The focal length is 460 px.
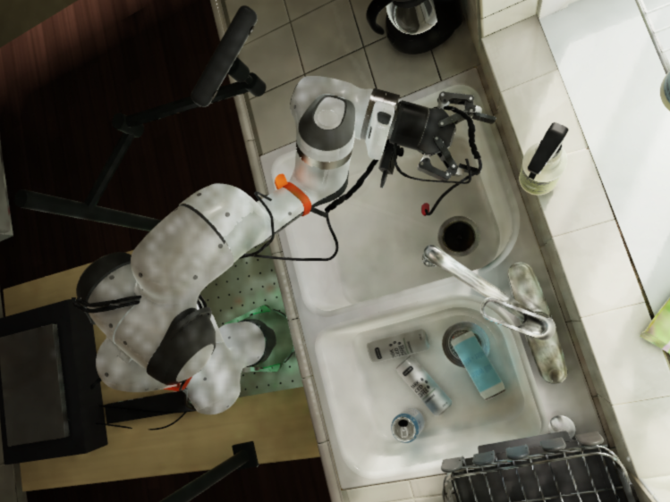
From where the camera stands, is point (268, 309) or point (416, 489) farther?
point (268, 309)

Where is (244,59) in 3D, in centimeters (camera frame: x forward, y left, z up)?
(122.1, 24.1, 51.2)

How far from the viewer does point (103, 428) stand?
58.05 inches

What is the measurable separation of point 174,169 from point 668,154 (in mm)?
2144

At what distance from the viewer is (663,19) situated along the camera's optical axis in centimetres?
82.7

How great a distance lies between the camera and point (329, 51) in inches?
44.92

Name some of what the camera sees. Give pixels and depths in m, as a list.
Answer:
- slim can (377,347): 1.179 m
- black coffee maker (446,12): 0.950 m
- dish rack (516,455): 0.802 m
- black rectangular box (21,369): 1.483 m
- drink container (405,422): 1.073 m

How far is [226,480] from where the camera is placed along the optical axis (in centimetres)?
213.4

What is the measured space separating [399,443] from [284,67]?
100.8 cm

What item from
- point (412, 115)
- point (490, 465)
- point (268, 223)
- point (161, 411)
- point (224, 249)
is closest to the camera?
point (224, 249)

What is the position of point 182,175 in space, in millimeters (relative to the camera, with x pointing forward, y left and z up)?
(2371, 794, 392)

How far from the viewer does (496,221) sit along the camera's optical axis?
1198mm

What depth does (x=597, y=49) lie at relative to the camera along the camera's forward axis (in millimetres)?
859

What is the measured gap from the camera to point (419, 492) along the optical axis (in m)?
0.979

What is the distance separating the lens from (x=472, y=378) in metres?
1.109

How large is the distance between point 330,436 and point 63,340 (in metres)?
0.965

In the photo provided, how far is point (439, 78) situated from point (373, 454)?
2.951ft

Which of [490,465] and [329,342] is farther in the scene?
[329,342]
